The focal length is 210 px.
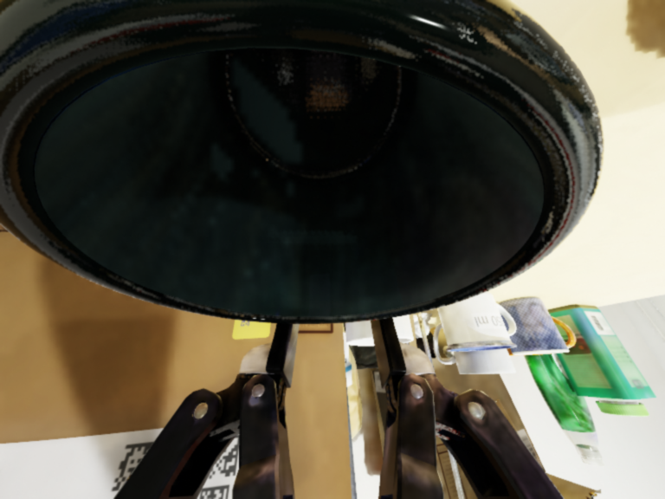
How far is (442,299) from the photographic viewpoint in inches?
2.84

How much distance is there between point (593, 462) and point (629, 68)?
26.91 inches

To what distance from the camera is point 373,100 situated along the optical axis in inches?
3.82

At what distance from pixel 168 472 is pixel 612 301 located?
745 millimetres

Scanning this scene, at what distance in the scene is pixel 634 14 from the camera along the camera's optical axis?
7.9cm

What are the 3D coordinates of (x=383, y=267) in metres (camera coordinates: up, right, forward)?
(-0.008, 0.023, 0.095)

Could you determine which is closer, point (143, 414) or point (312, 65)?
point (312, 65)

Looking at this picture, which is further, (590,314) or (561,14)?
(590,314)

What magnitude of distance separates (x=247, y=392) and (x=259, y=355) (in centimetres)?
1.6

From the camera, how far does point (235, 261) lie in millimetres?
89

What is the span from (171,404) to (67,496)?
0.050 metres

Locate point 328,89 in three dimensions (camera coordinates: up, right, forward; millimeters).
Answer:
(70, -2, 93)

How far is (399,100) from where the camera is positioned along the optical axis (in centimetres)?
9.6

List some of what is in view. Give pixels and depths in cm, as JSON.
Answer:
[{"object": "green bottle", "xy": [608, 377], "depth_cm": 39.6}, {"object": "white mug", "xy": [471, 325], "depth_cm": 32.8}]

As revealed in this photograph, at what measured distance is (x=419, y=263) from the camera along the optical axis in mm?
82

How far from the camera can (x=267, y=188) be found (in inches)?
4.60

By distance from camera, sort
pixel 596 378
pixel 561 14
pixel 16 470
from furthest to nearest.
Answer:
pixel 596 378 → pixel 16 470 → pixel 561 14

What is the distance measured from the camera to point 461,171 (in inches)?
2.37
